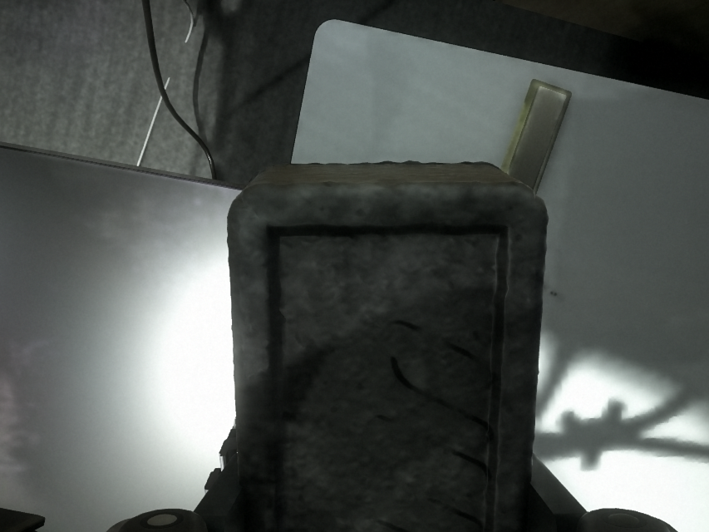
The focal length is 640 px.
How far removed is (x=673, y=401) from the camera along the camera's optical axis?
217mm

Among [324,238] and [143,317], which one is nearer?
[324,238]

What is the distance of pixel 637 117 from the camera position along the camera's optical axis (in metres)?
0.204

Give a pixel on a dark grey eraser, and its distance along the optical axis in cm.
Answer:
[435, 404], 10.6 cm

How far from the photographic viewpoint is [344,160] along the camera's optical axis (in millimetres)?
205

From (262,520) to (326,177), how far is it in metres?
0.059

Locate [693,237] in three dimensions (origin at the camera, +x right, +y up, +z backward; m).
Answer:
(0.112, 0.009, -0.209)

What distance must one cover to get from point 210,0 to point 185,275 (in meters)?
0.799

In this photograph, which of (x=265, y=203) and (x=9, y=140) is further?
(x=9, y=140)

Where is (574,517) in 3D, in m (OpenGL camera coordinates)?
(0.033, -0.037, -0.094)

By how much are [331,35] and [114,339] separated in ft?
0.497

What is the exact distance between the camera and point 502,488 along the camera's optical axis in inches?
4.28

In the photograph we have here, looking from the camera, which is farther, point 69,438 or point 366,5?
point 366,5

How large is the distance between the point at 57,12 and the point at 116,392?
864 millimetres

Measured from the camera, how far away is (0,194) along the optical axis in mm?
254

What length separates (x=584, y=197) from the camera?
0.207 m

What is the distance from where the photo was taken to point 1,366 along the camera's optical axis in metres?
0.267

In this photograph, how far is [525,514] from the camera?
11.0 centimetres
